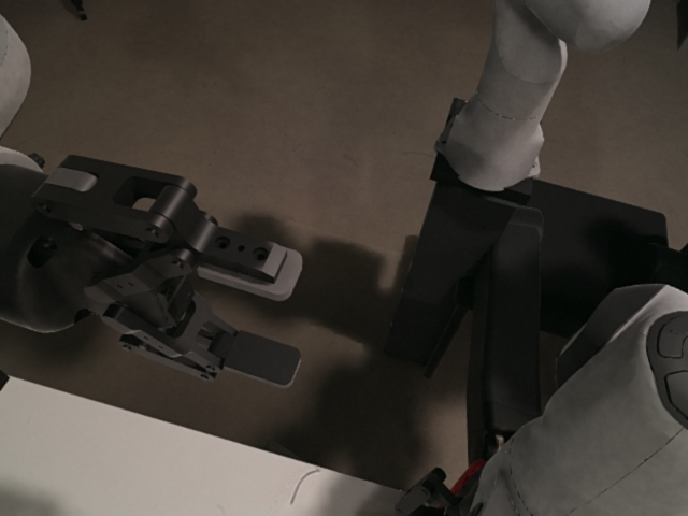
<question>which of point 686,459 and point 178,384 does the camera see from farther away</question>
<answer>In this photo, of point 686,459 and point 178,384, the more distant one is point 178,384.</answer>
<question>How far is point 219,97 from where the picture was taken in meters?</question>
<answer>The distance between the lens and point 219,97 is 2.04 metres.</answer>
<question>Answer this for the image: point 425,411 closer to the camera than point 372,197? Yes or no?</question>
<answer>Yes</answer>
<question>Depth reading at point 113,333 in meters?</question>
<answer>Judging by eye, point 113,333 is 1.46 metres from the camera.</answer>
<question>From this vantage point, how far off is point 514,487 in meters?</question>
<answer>Measured from the camera, point 514,487 is 0.33 metres away.</answer>
